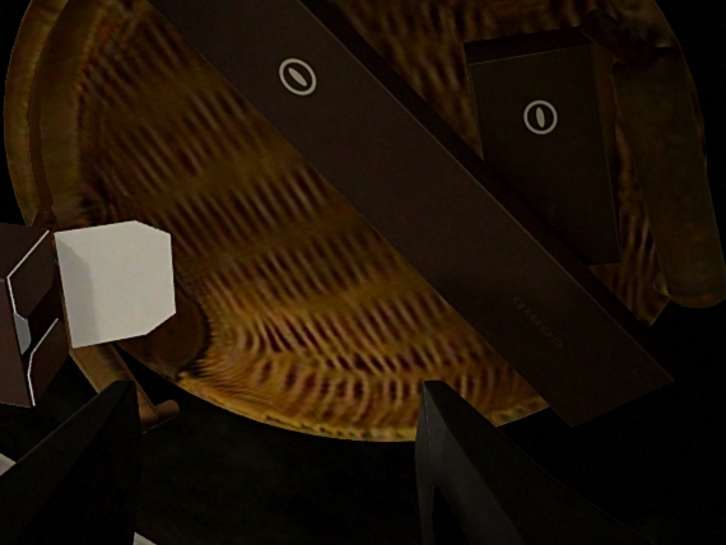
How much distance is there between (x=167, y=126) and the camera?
10.74 inches

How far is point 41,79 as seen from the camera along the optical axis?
0.251m

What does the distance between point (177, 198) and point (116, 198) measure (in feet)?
0.077

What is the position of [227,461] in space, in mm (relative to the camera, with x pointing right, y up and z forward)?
(-67, -93, 400)

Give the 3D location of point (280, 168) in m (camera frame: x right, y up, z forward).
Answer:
(-0.028, 0.035, 0.278)

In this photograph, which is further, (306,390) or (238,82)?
(306,390)

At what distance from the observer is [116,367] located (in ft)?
0.923

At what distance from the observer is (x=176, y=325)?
0.321m

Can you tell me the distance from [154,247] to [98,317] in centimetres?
1.9

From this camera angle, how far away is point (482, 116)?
242mm

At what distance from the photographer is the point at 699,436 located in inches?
13.65

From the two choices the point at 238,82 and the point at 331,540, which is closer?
the point at 238,82

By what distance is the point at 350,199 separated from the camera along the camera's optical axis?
0.251 meters

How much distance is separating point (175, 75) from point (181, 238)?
0.067 meters

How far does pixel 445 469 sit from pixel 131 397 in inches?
1.66

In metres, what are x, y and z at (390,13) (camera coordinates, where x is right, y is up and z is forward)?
(0.008, 0.075, 0.240)

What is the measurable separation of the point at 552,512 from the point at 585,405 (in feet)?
0.675

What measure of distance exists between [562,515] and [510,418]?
23.0 cm

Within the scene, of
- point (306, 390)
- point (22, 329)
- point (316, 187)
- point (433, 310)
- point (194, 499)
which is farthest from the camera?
point (194, 499)

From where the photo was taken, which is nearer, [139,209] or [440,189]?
[440,189]

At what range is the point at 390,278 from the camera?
0.303 metres

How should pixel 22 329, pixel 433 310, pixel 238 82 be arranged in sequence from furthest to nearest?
pixel 433 310 > pixel 238 82 > pixel 22 329

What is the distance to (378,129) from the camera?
0.772 ft
